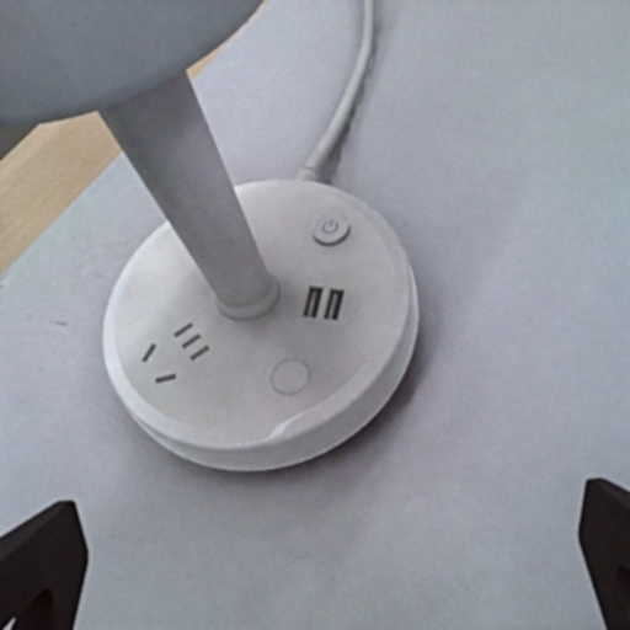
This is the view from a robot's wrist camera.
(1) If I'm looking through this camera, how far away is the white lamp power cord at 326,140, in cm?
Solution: 29.4 centimeters, roughly.
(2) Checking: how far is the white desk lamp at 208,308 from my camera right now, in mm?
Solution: 234 millimeters or so.
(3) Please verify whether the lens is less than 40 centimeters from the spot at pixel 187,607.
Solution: yep
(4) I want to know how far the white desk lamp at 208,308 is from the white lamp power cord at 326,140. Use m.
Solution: 0.108 meters
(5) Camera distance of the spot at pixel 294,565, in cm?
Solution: About 20.9 centimeters.
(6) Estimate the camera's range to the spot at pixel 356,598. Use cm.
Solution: 20.0 centimeters from the camera.
